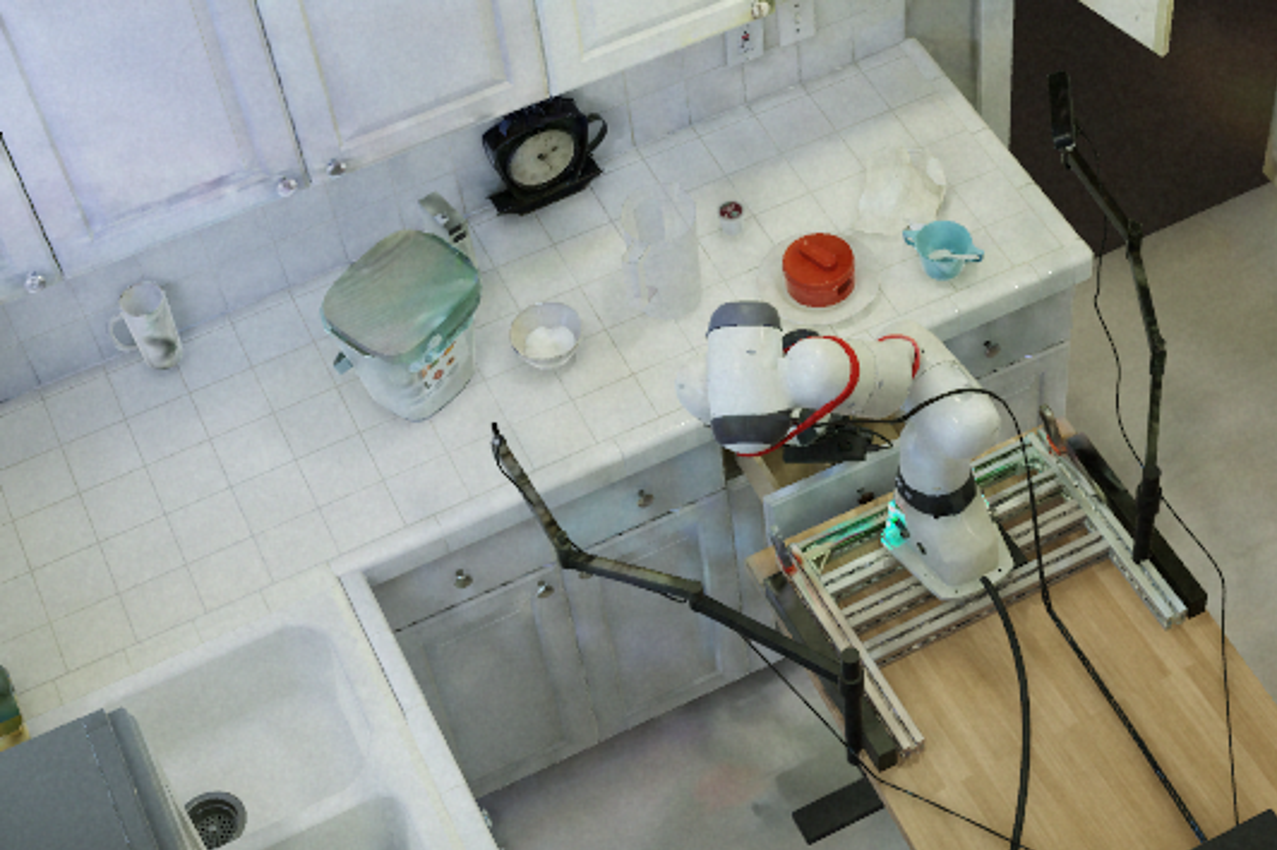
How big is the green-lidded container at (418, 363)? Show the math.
Actual size ≈ 26.8 cm
Edges: (362, 384), (461, 252)
Size in the image = sqrt((461 - 362)^2 + (384 - 252)^2) = 165 px
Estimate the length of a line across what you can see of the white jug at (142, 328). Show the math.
Actual size ≈ 10.8 cm
Edges: (110, 339), (172, 318)
Size in the image = sqrt((172 - 110)^2 + (339 - 318)^2) = 65 px
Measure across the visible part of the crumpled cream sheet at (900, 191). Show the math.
Actual size ≈ 14.3 cm
Edges: (864, 182), (940, 202)
Size in the image = sqrt((940 - 864)^2 + (202 - 182)^2) = 79 px
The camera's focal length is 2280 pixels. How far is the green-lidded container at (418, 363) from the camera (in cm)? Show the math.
Depth = focal length * actual size / size in the image = 2280 * 26.8 / 165 = 370.3 cm
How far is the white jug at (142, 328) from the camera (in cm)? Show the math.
Depth = focal length * actual size / size in the image = 2280 * 10.8 / 65 = 378.8 cm
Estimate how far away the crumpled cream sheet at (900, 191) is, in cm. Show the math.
Depth = focal length * actual size / size in the image = 2280 * 14.3 / 79 = 412.7 cm
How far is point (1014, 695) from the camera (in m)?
3.515
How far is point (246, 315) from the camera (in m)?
3.927
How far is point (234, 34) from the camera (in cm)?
315.6
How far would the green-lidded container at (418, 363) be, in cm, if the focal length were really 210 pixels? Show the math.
Depth = focal length * actual size / size in the image = 210 * 26.8 / 165 = 34.1 cm
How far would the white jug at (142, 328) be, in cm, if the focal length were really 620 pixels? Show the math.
Depth = focal length * actual size / size in the image = 620 * 10.8 / 65 = 103.0 cm
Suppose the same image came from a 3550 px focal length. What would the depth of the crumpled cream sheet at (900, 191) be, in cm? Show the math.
Depth = focal length * actual size / size in the image = 3550 * 14.3 / 79 = 642.6 cm
